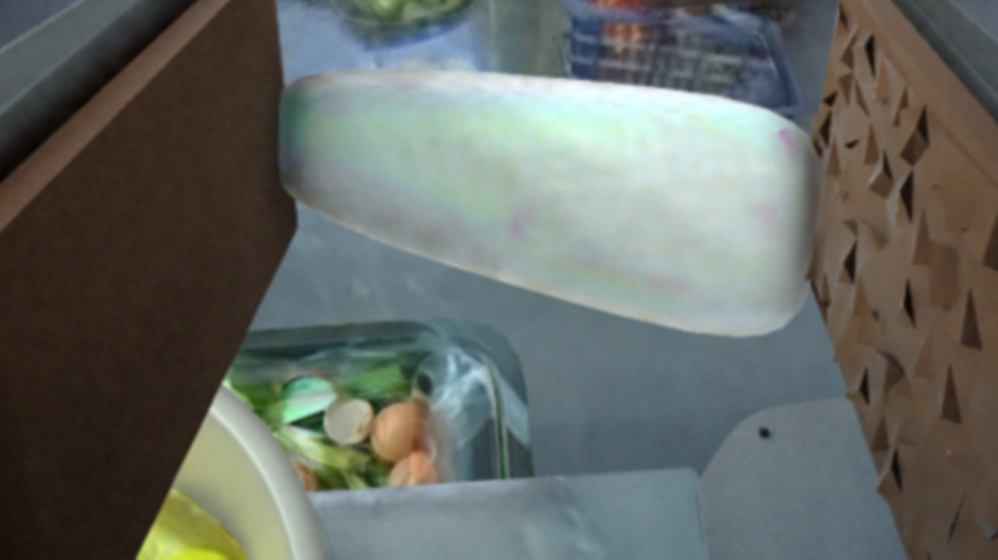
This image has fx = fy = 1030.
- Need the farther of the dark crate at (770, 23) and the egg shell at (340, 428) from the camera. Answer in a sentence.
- Checking the dark crate at (770, 23) against the egg shell at (340, 428), the farther from the camera turns out to be the dark crate.
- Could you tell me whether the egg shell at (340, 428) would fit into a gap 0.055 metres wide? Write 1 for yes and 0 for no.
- 1
